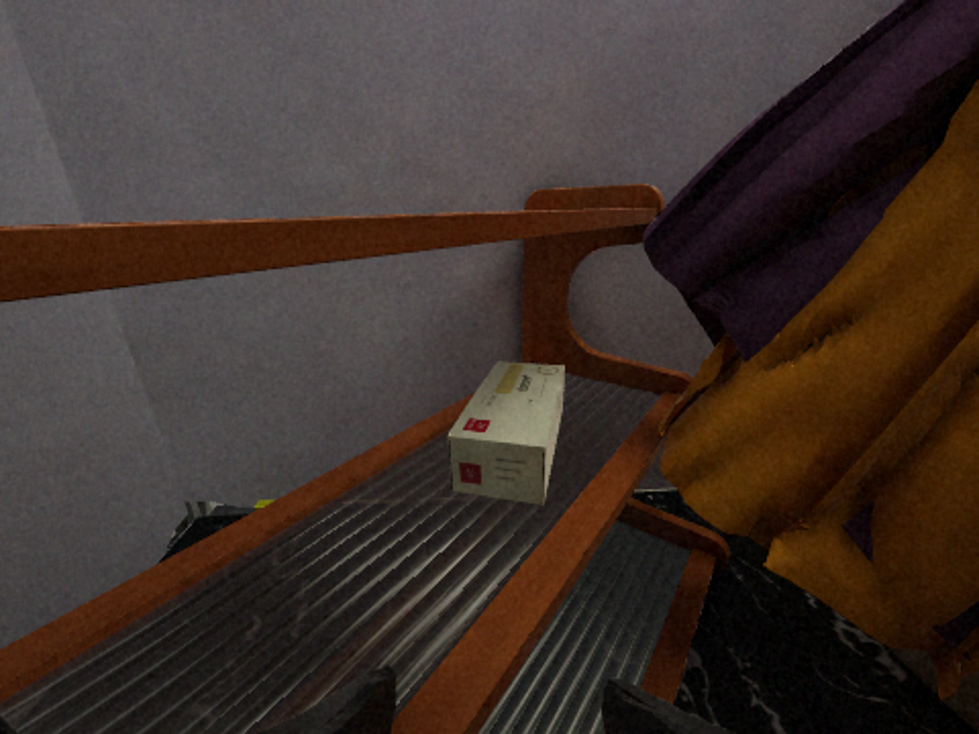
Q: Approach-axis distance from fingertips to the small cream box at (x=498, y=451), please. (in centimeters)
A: 10.2 centimeters more.
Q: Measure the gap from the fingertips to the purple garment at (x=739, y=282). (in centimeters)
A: The gap is 19.7 centimeters.
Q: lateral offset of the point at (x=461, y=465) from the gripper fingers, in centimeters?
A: Roughly 1.6 centimeters left for the point at (x=461, y=465).
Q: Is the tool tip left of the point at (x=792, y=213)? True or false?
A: True
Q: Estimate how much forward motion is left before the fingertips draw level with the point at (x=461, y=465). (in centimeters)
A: Close to 10.8 centimeters.
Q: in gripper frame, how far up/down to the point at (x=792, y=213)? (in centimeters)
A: Move the gripper 11.8 centimeters up.
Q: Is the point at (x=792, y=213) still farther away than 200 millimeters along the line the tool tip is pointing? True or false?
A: False
